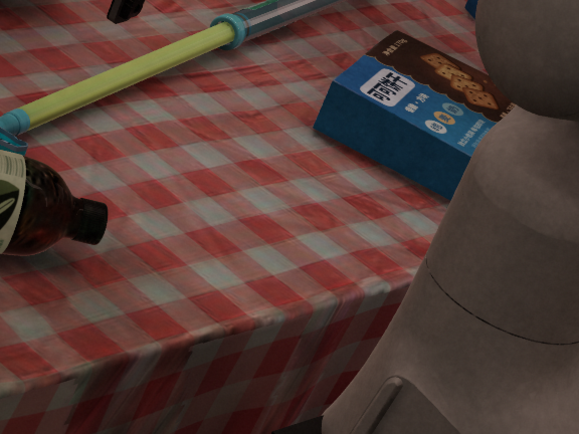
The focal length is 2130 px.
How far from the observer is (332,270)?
1536 mm

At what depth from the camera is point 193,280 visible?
1449 mm

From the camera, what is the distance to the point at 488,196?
3.985 ft

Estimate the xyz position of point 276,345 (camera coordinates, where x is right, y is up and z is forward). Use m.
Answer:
(-0.009, -0.089, 1.475)

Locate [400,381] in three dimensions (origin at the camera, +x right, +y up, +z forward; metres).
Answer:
(0.065, -0.097, 1.252)

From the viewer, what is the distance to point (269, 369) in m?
1.492

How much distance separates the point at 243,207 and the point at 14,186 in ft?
0.871

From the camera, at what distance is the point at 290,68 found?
1.820m

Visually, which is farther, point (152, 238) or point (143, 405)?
point (152, 238)

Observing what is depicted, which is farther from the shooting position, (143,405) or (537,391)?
(143,405)

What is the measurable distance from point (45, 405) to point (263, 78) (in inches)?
21.60

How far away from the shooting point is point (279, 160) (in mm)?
1660

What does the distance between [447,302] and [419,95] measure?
20.56 inches

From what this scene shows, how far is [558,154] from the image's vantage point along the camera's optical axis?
1215 millimetres

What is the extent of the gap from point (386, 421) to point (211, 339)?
17.9cm

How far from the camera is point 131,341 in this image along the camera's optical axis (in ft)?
4.443

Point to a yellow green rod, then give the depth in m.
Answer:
(139,68), 1.653 m

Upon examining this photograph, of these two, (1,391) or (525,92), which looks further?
(1,391)
